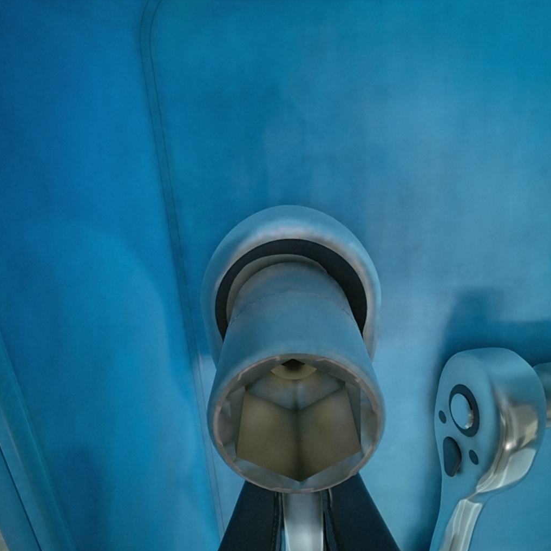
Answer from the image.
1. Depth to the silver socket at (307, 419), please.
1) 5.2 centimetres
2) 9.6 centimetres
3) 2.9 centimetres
1)
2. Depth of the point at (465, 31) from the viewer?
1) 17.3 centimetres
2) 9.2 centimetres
2)
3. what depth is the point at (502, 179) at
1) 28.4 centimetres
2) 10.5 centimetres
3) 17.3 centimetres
2)
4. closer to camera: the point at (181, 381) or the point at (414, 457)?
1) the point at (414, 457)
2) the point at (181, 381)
2)
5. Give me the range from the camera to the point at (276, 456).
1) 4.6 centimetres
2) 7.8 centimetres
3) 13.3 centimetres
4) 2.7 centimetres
1)
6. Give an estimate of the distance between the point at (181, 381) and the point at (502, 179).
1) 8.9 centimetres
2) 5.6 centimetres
1)
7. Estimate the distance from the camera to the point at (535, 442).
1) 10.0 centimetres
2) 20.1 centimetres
1)
